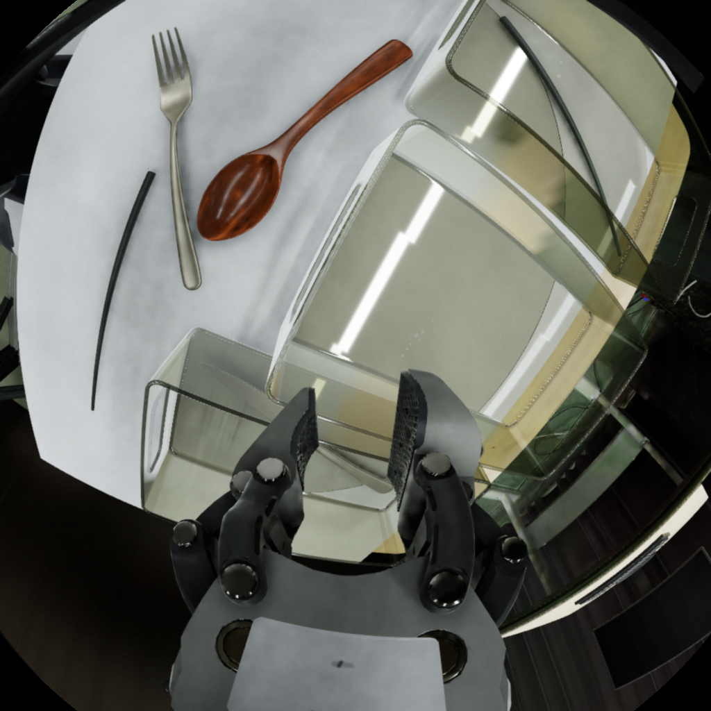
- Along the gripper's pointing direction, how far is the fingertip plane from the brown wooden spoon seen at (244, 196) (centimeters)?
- around 10.0 cm
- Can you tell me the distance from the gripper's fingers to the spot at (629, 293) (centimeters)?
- around 36.0 cm
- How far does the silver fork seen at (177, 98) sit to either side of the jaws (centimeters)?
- left 12.1 cm
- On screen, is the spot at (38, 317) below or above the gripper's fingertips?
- above
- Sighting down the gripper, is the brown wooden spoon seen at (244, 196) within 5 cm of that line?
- no
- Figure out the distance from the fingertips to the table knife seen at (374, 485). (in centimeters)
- around 21.2 cm
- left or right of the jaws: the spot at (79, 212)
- left
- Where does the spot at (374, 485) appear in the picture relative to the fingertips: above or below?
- below
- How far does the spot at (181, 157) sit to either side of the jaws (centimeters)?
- left 11.9 cm
